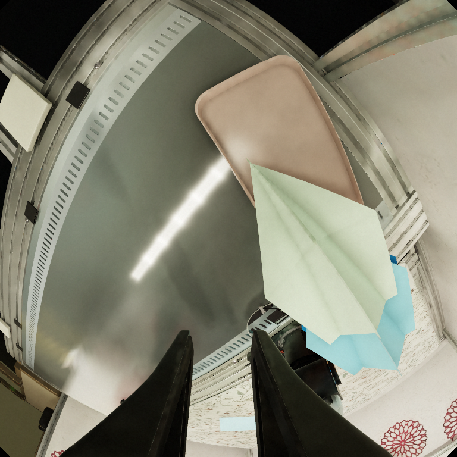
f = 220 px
### What's the left-right and up-down distance between where the gripper is pointing and the light blue paper plane at pixel <362, 348>? Round it.
6 in to the right and 5 in down should do it.

### closest to fingertips? the spot at <18, 169> / the mint paper plane at pixel <309, 254>
It's the mint paper plane at pixel <309, 254>.

### What distance along the pointing axis separates the jaws from the light blue paper plane at pixel <362, 348>? Round it.
Approximately 2 in.

### Which way should I jog the tool to line it up with the spot at <288, 61>, left or right?
Hmm, right.

### Is the gripper pointing at the spot at <291, 181> tightly enough, meaning within 1.4 in? Return a boolean.
false

### How far does the hand need to go straight ahead to be even with the spot at <288, 61>? Round it.
7 in.

